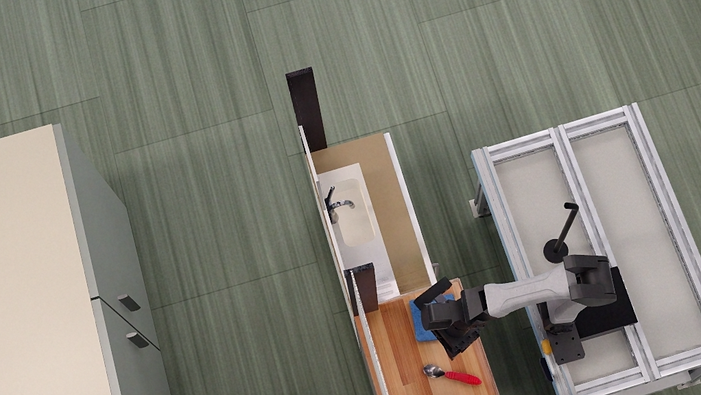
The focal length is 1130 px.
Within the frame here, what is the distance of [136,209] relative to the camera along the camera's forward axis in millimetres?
3345

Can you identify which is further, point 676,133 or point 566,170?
point 676,133

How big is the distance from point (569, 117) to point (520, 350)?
0.720 meters

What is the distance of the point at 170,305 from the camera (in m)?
3.248

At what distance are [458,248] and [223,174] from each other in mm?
730

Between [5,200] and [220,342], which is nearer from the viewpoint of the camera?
[5,200]

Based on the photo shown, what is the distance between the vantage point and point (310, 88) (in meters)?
2.533

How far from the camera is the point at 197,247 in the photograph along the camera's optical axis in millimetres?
3298

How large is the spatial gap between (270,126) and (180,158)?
28.6 cm

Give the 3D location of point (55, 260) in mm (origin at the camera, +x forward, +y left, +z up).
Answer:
(2564, 671, -142)

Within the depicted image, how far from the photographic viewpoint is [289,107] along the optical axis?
3.423m

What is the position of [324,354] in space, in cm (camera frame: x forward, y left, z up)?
(318.2, 7.3, -44.3)

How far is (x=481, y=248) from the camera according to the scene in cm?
325.6

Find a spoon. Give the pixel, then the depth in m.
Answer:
(431, 368), 2.630 m

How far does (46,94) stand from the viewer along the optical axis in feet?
11.403

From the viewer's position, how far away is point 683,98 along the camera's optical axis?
3370mm

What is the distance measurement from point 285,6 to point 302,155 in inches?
19.72

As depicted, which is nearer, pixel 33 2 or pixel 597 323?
pixel 597 323
